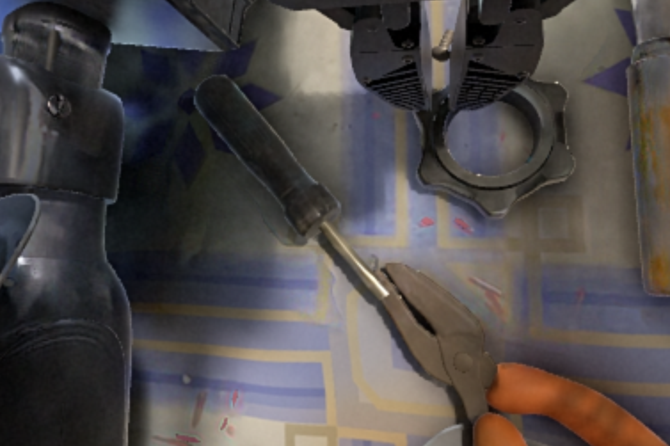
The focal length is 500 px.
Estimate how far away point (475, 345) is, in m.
0.206
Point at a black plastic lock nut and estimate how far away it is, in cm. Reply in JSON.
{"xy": [512, 187], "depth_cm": 21.3}
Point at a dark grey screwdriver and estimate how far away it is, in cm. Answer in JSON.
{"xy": [310, 217], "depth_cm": 21.8}
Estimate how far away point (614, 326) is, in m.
0.205
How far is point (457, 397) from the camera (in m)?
0.214
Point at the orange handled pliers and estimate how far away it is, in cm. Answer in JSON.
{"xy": [612, 434], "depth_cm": 18.3}
